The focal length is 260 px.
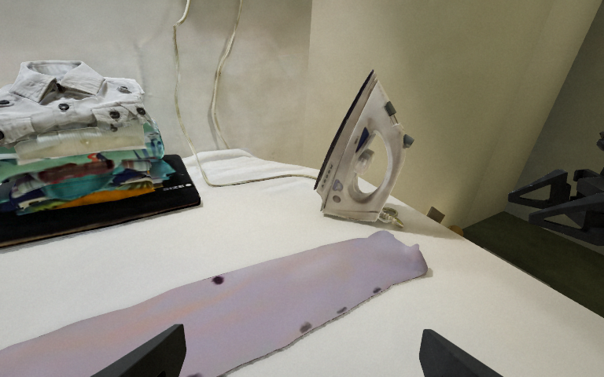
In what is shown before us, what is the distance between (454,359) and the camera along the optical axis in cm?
7.9

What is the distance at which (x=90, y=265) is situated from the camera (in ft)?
1.188

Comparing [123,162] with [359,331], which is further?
[123,162]

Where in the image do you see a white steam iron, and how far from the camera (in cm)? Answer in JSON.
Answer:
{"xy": [352, 157], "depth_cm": 44.1}

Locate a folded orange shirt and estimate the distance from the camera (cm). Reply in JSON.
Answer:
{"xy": [57, 203], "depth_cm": 42.2}

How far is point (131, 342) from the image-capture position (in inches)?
10.54

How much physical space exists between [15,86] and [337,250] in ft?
1.877

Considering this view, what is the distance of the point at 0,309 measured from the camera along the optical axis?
0.972 ft

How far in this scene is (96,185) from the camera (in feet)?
1.445

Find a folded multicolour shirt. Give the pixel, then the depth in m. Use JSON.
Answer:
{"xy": [75, 173], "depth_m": 0.413}

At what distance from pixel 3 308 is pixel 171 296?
18.0cm

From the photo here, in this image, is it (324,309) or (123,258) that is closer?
(324,309)

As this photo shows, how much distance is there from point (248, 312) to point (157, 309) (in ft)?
0.339

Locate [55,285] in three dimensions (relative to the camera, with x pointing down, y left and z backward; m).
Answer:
(0.121, 0.308, -0.330)

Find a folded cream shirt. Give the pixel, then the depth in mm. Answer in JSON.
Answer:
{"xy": [83, 143], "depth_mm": 404}

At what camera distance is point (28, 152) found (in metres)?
0.380

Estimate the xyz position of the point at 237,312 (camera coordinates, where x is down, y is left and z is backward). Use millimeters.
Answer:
(145, 74, -306)

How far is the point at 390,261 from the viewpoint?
1.303 ft

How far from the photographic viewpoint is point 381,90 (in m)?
0.405

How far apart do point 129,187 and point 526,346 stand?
23.99 inches

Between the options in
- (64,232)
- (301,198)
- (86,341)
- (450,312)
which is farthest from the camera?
(301,198)
